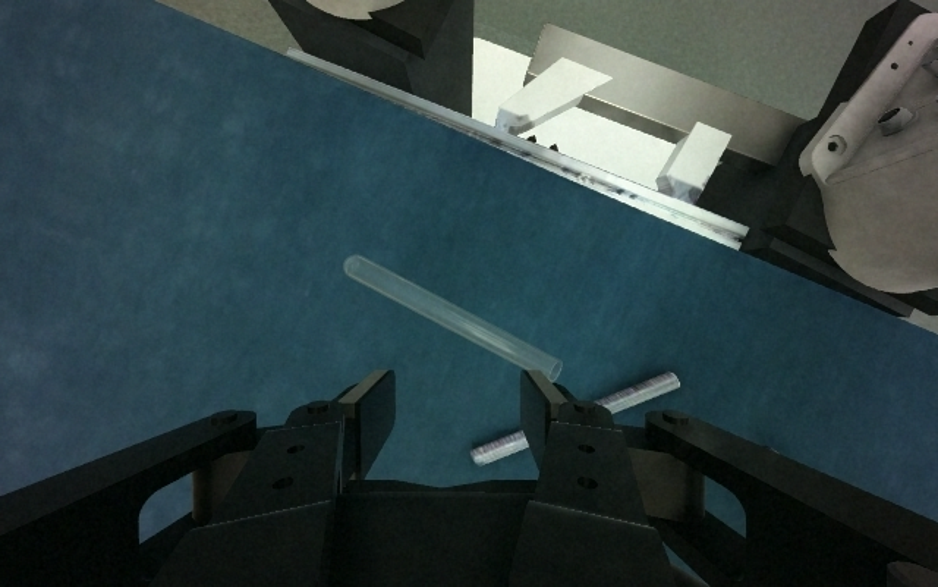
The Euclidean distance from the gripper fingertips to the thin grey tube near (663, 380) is 23 centimetres.
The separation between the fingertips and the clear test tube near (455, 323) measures 14 centimetres.
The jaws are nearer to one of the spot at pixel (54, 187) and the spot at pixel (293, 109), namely the spot at pixel (293, 109).
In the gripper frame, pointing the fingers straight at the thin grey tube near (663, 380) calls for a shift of 17 centimetres right and 4 centimetres down.
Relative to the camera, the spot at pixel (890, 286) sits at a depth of 26 centimetres.
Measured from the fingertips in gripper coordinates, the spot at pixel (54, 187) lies 36 centimetres left, 13 centimetres up and 16 centimetres forward.
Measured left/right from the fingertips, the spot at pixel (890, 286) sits 34 centimetres right.
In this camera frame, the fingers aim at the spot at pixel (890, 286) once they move up.
